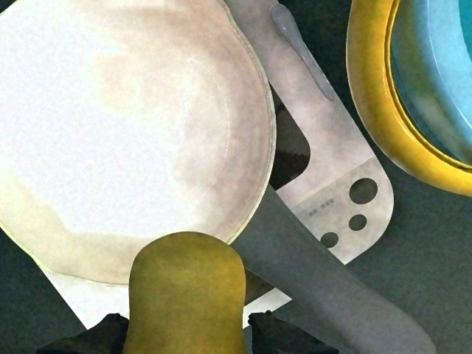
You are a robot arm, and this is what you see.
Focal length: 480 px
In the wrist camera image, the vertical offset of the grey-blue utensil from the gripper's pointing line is 0.075m up.
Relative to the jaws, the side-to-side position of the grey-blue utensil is 0.035m to the right.
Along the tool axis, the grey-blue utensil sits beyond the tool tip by 0.089m.
